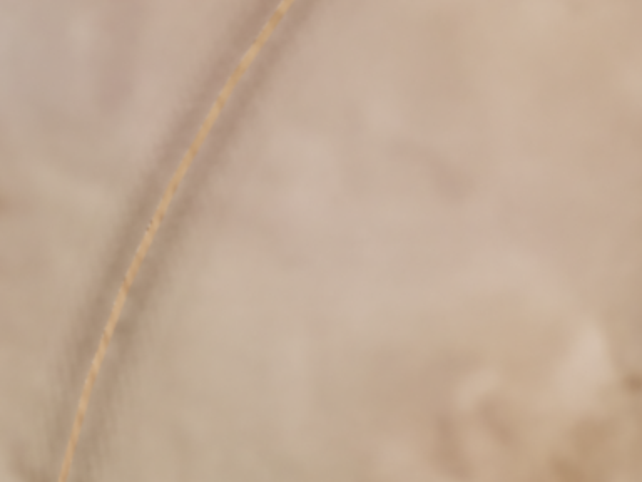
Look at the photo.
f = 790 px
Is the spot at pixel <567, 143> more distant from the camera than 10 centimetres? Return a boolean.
True
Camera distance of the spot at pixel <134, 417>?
17.6 centimetres
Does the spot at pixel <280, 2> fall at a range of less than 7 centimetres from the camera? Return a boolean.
False
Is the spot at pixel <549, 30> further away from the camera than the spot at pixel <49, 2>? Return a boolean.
True
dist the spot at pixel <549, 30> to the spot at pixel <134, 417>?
12.5 centimetres
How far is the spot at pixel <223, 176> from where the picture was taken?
16.6 centimetres
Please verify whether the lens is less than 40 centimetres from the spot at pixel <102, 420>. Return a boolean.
True
